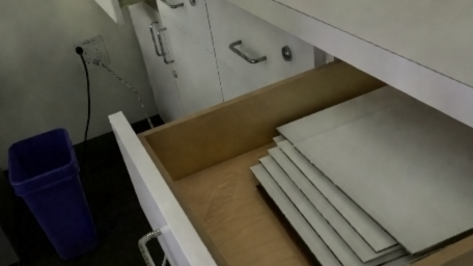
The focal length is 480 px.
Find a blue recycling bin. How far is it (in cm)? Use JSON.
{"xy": [64, 220], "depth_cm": 152.0}
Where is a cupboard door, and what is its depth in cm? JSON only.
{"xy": [205, 82], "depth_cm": 125.6}
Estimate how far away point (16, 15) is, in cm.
170.2
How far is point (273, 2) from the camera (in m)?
0.70
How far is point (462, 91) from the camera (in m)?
0.43
